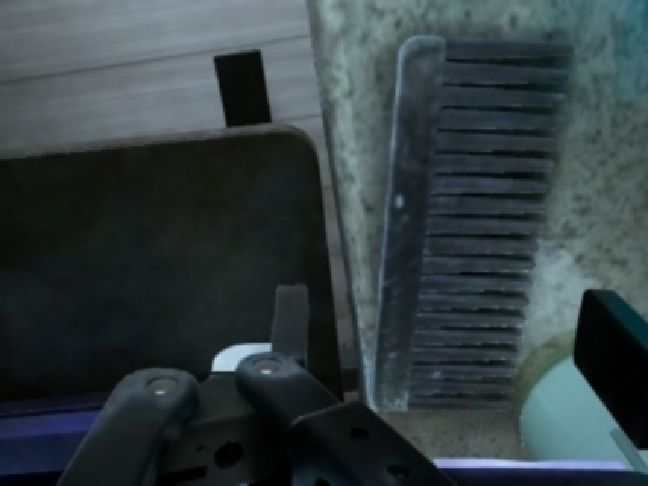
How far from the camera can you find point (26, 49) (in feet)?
3.276

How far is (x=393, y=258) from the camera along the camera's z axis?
0.806 ft

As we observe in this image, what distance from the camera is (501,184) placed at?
0.237 meters

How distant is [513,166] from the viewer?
235 mm

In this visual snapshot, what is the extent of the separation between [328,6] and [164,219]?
0.181 metres

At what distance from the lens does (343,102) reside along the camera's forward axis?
22.9 centimetres

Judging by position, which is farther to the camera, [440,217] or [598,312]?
[440,217]

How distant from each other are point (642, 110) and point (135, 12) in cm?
90.7

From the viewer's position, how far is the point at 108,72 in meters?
1.014

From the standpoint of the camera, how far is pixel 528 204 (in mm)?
241

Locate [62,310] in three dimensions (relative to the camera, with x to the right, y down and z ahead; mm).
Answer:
(-156, 40, 378)

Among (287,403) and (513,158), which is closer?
(287,403)

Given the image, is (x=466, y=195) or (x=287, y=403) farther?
(x=466, y=195)

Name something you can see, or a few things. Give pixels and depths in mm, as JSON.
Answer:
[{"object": "black comb", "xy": [421, 93], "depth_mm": 223}]

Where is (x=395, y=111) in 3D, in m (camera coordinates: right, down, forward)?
(0.025, -0.046, 0.225)

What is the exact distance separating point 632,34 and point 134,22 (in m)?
0.905

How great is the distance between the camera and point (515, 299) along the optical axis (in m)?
0.256

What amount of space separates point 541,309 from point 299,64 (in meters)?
0.827
